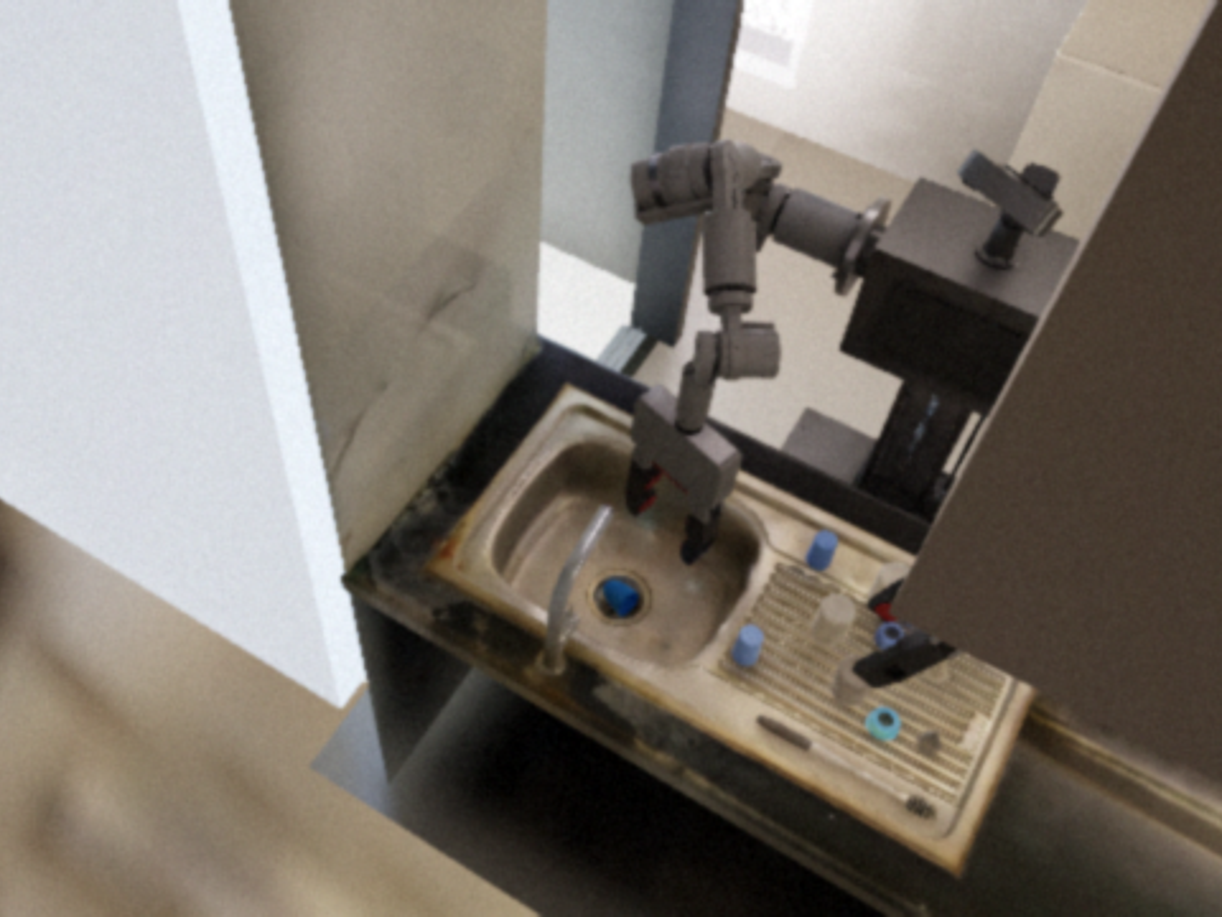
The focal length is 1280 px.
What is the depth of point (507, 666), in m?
1.991
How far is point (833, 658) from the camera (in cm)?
202.4
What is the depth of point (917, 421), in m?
2.542
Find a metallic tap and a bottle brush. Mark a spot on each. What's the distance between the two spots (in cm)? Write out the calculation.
Metallic tap: pixel (566, 625), depth ≈ 195.4 cm
Bottle brush: pixel (925, 808), depth ≈ 186.2 cm
Gap across the image ≈ 57.6 cm
Depth gap = 195.4 - 186.2 = 9.2 cm
Distance = sqrt(gap across the image^2 + depth gap^2) = sqrt(57.6^2 + 9.2^2) = 58.3 cm
